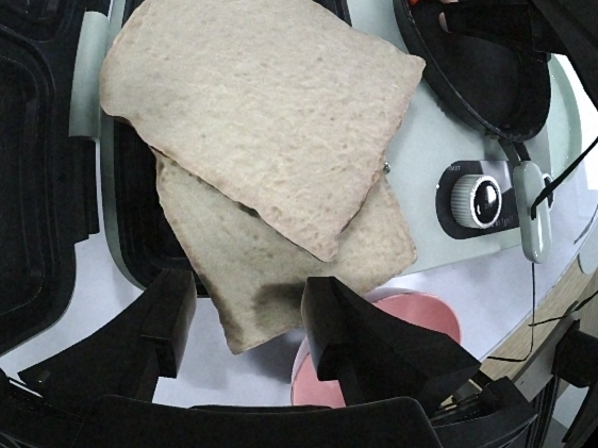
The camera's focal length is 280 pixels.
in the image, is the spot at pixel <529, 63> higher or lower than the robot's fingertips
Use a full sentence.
The spot at pixel <529, 63> is higher in the image.
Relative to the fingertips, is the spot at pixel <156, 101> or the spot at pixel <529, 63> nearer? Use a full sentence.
Considering the spot at pixel <156, 101> and the spot at pixel <529, 63>, the one nearest the gripper tips turns out to be the spot at pixel <156, 101>.
